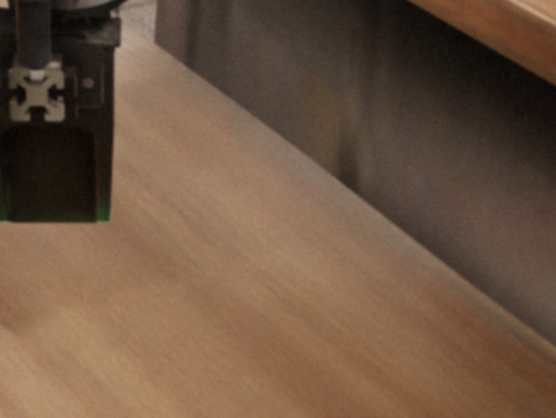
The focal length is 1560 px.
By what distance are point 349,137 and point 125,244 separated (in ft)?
1.228

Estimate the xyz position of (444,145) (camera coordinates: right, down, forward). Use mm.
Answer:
(79, -30, 741)

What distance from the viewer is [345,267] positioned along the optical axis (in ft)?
1.693

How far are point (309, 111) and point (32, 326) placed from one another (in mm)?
507

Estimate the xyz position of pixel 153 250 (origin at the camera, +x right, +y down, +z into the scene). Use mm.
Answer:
(-41, 14, 512)

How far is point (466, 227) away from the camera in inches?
28.77

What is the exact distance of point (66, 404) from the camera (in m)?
0.440

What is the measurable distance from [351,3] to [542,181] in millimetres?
228

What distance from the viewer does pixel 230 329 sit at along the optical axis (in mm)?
479

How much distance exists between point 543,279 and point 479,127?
0.076 meters

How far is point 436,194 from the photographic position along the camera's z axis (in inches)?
29.70

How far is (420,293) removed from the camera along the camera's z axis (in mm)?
508

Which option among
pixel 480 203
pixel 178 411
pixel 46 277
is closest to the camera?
pixel 178 411

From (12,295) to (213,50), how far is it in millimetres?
792

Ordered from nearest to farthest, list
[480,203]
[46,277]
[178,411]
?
[178,411]
[46,277]
[480,203]

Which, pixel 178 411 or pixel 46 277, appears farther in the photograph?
pixel 46 277

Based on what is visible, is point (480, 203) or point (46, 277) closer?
point (46, 277)

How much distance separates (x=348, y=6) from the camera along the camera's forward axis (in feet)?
2.854

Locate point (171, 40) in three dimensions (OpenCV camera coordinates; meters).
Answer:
(-0.100, -0.158, 1.459)

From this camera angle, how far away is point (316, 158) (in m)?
0.943

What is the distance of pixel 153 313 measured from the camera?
1.580 feet

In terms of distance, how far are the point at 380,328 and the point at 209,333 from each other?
5.4 centimetres
